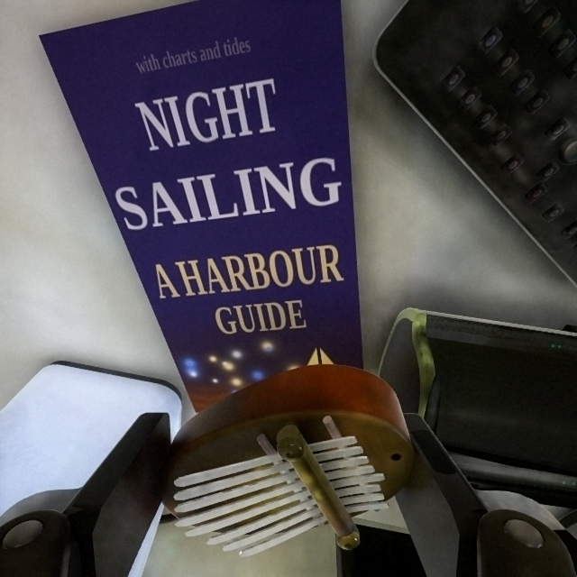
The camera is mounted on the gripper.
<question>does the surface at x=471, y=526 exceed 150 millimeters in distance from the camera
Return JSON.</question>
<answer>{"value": false}</answer>
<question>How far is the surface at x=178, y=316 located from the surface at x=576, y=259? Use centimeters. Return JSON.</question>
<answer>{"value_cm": 18.2}</answer>
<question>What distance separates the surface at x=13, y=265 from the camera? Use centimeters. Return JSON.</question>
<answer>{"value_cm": 20.2}</answer>
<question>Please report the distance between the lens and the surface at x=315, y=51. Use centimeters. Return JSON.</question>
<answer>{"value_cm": 11.9}</answer>
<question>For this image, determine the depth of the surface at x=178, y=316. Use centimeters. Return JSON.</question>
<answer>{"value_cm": 18.2}</answer>
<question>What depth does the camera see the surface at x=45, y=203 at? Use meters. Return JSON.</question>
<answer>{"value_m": 0.181}</answer>
